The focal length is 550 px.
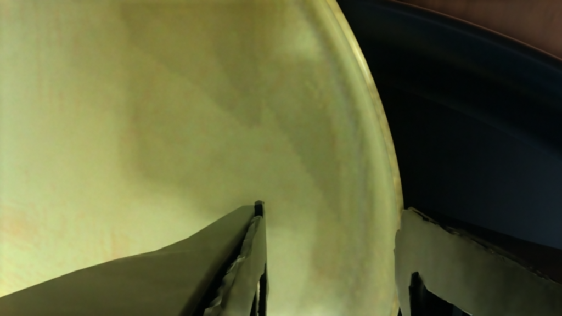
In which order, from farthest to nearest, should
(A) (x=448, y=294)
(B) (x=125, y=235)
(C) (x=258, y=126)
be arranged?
(B) (x=125, y=235) → (C) (x=258, y=126) → (A) (x=448, y=294)

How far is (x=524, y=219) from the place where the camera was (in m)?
0.119

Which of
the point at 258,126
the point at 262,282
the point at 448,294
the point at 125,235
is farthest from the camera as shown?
the point at 125,235

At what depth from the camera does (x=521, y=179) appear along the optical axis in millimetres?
118

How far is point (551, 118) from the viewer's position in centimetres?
10.0

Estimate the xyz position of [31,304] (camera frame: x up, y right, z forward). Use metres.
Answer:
(-0.010, -0.017, 0.038)

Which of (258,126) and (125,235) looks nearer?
(258,126)

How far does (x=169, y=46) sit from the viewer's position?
121mm

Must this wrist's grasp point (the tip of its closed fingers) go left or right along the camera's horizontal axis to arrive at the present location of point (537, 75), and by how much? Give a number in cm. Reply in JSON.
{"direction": "right", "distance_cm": 3.4}

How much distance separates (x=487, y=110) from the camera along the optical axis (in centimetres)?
11.7

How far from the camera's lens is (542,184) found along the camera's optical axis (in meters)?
0.116

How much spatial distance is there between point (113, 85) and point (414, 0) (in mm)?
72

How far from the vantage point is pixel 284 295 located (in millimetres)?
139

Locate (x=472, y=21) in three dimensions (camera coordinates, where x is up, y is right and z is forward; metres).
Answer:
(0.030, 0.042, 0.119)

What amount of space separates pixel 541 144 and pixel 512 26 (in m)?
0.026

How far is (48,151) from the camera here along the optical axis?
0.477ft

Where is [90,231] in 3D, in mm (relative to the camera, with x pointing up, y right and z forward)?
(-20, -53, 152)

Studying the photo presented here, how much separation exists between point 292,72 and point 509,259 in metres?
0.070

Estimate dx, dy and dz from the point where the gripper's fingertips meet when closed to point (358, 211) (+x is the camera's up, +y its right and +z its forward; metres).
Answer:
(0.003, 0.008, 0.023)

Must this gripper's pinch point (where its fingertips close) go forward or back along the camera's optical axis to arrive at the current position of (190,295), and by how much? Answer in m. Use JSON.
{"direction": "back", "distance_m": 0.059}

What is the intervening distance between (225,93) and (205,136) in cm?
1.2

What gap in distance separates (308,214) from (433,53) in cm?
4.7

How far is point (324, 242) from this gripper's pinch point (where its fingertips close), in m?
0.031

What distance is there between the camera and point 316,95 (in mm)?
115

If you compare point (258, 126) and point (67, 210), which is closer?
point (258, 126)
